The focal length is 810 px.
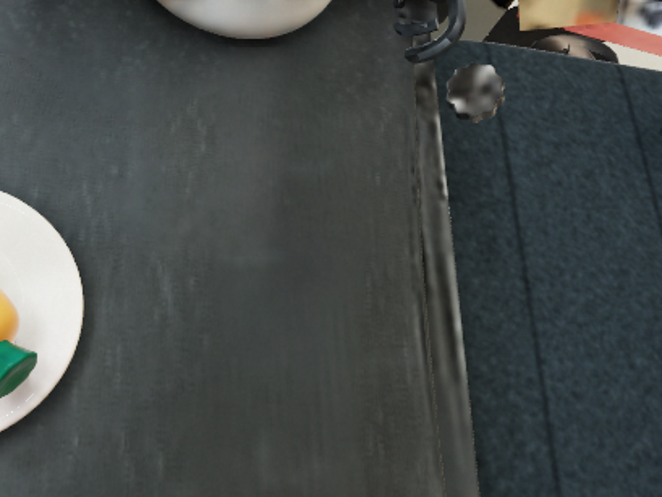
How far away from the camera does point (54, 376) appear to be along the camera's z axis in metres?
0.276

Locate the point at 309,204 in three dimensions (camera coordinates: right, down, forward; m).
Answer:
(-0.009, -0.019, 0.351)

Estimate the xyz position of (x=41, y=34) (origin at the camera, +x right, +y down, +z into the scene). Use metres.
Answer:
(-0.126, -0.093, 0.340)

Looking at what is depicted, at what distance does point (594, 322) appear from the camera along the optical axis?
696 mm

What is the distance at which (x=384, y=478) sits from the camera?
0.313 metres

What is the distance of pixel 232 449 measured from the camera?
29.8 centimetres

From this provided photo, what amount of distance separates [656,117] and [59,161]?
67.2 cm

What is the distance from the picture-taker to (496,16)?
3.629 ft

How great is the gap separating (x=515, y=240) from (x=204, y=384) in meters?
0.455

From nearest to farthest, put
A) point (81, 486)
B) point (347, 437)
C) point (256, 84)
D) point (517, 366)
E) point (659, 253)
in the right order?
point (81, 486) < point (347, 437) < point (256, 84) < point (517, 366) < point (659, 253)

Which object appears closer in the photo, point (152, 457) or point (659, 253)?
point (152, 457)

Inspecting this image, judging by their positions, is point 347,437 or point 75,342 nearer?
point 75,342

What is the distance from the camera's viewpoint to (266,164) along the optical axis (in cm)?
35.2

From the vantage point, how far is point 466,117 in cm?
39.1

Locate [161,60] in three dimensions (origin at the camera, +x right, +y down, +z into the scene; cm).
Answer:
(-7.6, -8.4, 35.5)

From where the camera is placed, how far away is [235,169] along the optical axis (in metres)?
0.346

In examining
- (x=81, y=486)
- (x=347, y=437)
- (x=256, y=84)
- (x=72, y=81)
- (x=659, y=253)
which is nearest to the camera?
(x=81, y=486)

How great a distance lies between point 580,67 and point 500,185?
18.7cm

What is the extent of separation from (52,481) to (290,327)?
10.7cm

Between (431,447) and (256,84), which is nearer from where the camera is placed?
(431,447)

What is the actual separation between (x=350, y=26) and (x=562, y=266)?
38.5cm

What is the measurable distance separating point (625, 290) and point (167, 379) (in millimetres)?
526

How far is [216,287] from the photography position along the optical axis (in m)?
0.321
